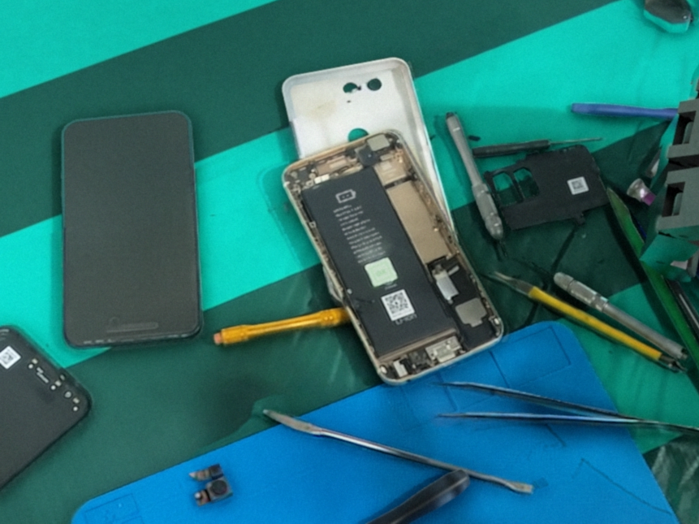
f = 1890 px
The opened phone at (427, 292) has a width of 7.4 cm.
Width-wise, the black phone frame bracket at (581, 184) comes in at 6.4 cm.
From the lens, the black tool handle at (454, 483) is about 96.7 cm away.
